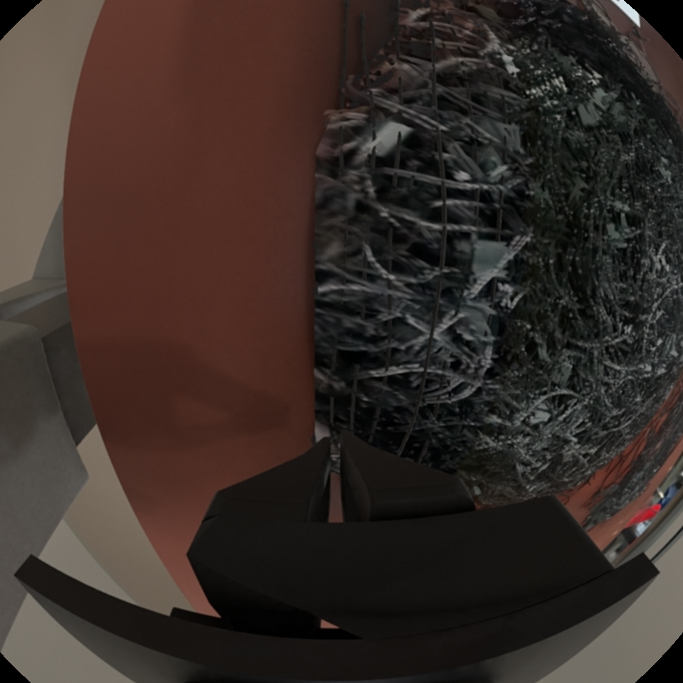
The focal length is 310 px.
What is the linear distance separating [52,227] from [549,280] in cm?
76.7

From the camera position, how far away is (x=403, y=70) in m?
0.081

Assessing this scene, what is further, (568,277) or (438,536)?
(568,277)

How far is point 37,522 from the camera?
12.9cm

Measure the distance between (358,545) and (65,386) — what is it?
0.300 meters

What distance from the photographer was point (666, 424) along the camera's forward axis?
0.560 feet

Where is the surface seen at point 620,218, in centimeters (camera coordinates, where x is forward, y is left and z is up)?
(8.1, -11.0, 4.9)

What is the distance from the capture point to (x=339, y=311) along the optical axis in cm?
11.5

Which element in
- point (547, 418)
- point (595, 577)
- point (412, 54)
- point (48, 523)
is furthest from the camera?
point (48, 523)

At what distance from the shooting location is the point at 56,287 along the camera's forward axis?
0.359m

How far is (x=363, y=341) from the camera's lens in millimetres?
115

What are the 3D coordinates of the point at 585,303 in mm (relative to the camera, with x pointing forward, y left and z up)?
(94, -94, 15)

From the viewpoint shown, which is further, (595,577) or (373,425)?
(373,425)

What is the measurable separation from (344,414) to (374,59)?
0.503 feet

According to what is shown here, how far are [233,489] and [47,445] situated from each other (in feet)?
0.801

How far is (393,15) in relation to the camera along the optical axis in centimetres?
7.5

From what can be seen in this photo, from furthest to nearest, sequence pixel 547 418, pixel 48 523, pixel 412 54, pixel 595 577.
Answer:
pixel 48 523
pixel 547 418
pixel 412 54
pixel 595 577

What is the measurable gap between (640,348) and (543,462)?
0.251ft

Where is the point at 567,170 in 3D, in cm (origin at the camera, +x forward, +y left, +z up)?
(7.4, -7.6, 5.7)

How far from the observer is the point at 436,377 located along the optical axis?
0.116 metres

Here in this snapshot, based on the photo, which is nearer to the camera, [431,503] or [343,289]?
[431,503]

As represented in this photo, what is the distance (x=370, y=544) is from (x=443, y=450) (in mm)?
99

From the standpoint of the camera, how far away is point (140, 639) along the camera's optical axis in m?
0.019
